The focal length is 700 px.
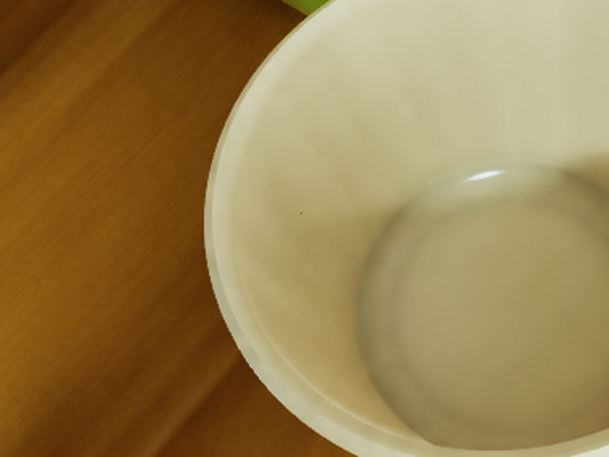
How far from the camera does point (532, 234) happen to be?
0.183 metres

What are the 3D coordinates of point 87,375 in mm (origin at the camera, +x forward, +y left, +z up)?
(217, 63, -43)

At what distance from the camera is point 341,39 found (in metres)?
0.138

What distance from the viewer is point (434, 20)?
0.464 feet

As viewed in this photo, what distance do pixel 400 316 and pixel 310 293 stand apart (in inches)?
1.47

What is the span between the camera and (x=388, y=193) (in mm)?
185

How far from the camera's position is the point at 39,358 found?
225mm

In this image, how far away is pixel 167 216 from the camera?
0.232 m

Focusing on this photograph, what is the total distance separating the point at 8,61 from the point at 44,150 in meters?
0.052

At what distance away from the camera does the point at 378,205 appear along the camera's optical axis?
18.5 centimetres

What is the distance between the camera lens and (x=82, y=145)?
0.256 m

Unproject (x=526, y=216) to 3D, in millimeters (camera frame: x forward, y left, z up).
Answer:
(185, -61, 4)

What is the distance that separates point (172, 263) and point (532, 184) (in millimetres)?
112

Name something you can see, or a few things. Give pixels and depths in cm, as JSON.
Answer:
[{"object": "cream mug", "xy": [590, 256], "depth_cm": 17.5}]

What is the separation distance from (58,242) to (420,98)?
0.138 meters
